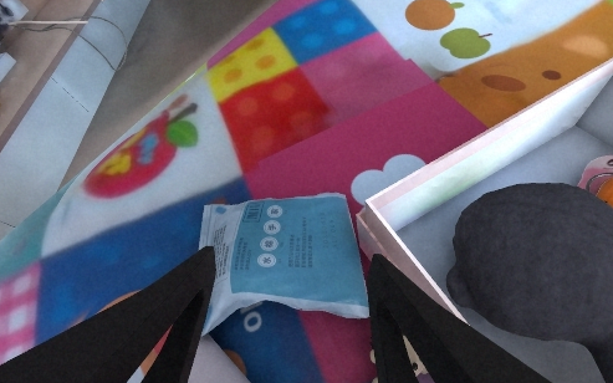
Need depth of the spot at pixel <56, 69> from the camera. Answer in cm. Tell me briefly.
The spot at pixel <56, 69> sits 116.5 cm from the camera.
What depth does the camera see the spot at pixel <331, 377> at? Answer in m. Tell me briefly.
The spot at pixel <331, 377> has a depth from the camera of 0.185 m.
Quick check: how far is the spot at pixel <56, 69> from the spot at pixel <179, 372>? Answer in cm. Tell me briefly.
Straight-line distance, the spot at pixel <56, 69> to the spot at pixel <179, 372>: 152.8 cm.
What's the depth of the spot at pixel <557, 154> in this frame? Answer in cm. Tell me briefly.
From the viewpoint of this photo, the spot at pixel <557, 154> is 22.8 cm away.
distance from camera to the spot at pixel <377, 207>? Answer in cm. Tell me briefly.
The spot at pixel <377, 207> has a depth from the camera of 17.5 cm.
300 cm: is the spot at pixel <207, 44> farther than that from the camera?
No
